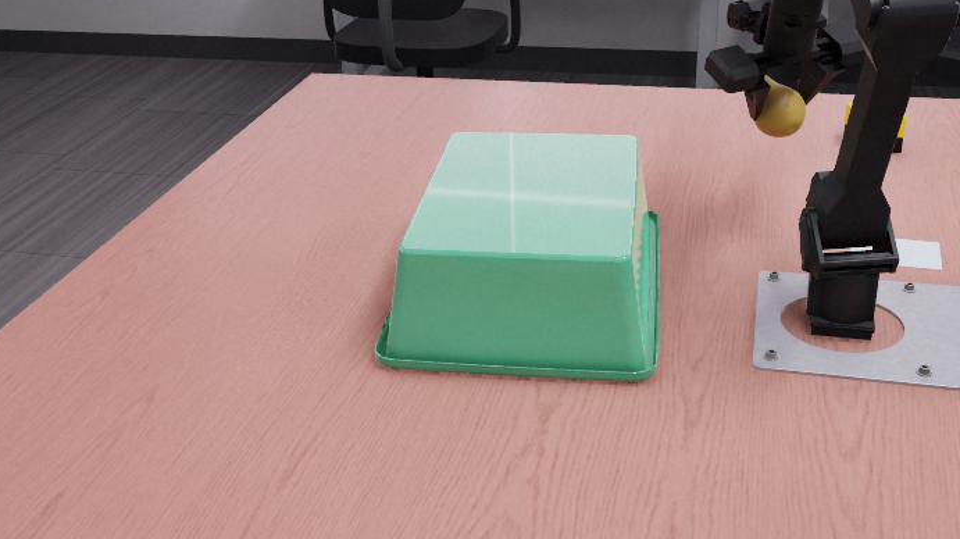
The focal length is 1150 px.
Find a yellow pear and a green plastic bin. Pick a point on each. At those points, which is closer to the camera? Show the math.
Yellow pear: at (784, 120), depth: about 138.9 cm
Green plastic bin: at (499, 275), depth: about 116.6 cm
Compare the depths: 116.6 < 138.9
Closer to the camera: green plastic bin
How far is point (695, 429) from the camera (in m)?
1.09
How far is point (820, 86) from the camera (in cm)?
138.8
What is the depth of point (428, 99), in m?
2.01
